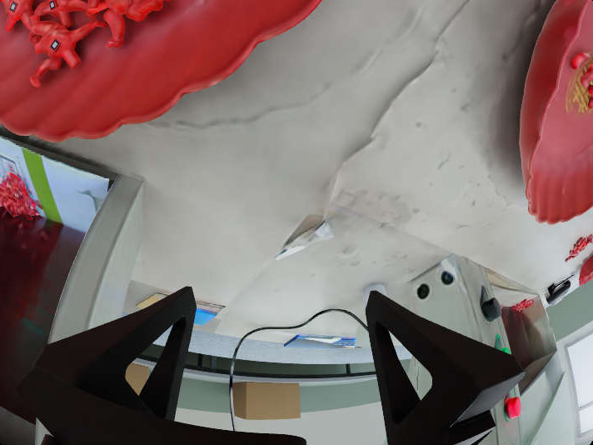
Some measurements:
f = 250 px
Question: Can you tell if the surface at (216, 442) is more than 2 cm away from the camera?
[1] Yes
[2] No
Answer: [1]

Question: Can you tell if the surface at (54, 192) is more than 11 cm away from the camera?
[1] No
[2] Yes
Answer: [2]

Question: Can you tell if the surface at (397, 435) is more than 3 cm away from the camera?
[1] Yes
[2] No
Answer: [1]

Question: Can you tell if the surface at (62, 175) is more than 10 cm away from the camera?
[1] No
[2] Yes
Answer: [2]

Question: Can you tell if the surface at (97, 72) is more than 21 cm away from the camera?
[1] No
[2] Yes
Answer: [1]

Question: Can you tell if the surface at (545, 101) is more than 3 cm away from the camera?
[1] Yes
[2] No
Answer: [1]

